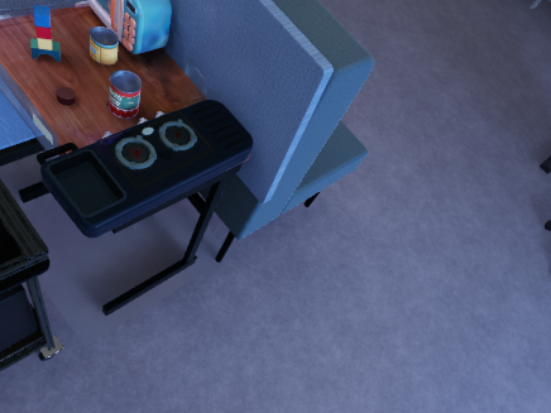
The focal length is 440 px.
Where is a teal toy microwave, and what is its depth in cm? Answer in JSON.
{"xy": [149, 10], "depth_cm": 103.1}
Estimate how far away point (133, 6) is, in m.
1.015
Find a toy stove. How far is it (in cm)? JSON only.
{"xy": [95, 174], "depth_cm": 93.7}
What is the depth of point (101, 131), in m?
1.002
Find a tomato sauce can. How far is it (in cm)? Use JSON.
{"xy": [119, 105], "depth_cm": 100.3}
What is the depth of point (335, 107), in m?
1.034
